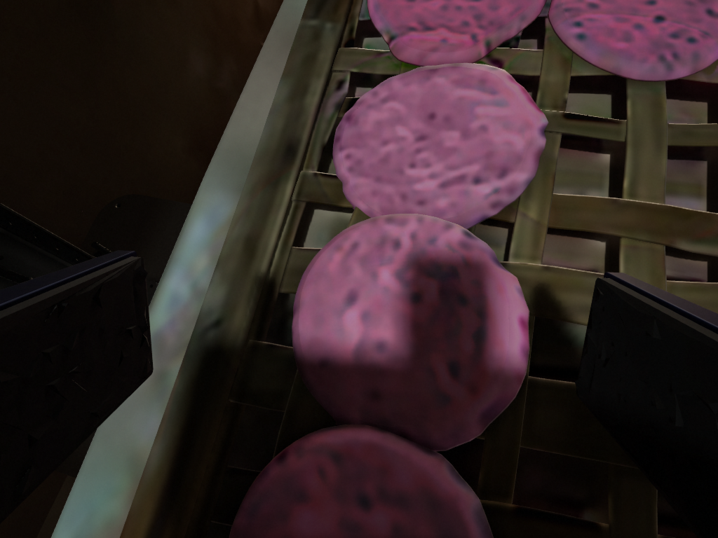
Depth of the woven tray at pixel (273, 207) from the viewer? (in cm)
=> 17.3 centimeters
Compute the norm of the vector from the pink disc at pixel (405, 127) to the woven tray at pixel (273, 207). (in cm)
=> 6.2 centimeters
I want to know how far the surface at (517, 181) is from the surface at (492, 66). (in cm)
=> 5.9 centimeters
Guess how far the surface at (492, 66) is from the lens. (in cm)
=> 18.6 centimeters
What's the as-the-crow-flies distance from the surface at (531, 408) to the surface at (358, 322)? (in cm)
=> 6.2 centimeters
